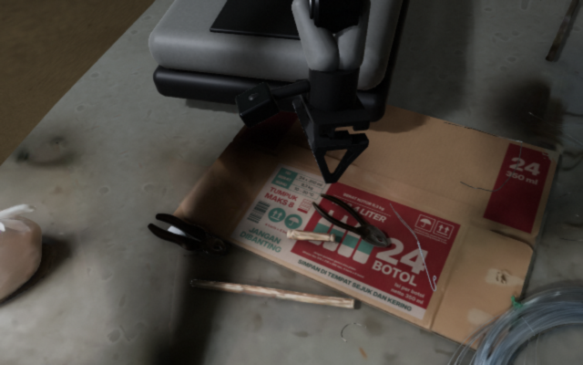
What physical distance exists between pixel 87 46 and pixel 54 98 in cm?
24.3

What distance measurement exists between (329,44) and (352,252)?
40.8cm

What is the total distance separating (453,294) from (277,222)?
1.036 ft

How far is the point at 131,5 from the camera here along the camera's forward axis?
1.71 m

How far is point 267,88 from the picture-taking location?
1.779ft

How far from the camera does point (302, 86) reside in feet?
1.77

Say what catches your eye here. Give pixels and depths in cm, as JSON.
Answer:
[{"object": "dark pliers", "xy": [373, 233], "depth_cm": 82.4}, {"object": "silver wire coil", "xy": [549, 310], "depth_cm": 71.6}, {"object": "long light wooden stick", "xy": [335, 303], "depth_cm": 76.0}]

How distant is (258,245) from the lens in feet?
2.76

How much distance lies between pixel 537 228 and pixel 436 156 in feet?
0.72

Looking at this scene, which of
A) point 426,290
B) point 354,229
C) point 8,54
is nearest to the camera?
point 426,290

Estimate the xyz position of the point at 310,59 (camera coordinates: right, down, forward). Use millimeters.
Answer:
(20, -131, 520)

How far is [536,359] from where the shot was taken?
681 mm

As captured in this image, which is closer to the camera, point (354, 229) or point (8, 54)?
point (354, 229)

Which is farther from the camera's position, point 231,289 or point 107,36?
point 107,36

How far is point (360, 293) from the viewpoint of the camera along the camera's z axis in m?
0.77

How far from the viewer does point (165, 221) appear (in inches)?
34.98

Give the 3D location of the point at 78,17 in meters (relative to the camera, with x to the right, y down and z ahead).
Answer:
(-0.738, -0.571, 1.687)

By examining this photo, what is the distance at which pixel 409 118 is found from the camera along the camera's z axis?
1.00m
